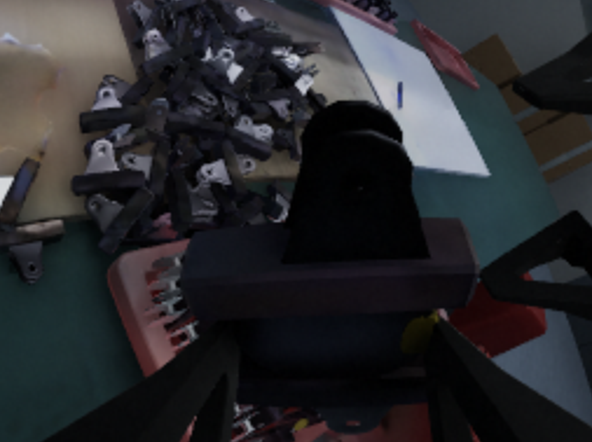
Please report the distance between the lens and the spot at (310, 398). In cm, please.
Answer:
12.0
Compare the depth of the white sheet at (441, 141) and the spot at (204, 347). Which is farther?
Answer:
white sheet at (441, 141)
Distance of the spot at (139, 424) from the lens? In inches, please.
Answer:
2.4
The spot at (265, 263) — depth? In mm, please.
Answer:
87
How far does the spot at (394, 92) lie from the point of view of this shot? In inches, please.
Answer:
38.5
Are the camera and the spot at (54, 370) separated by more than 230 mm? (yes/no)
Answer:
yes
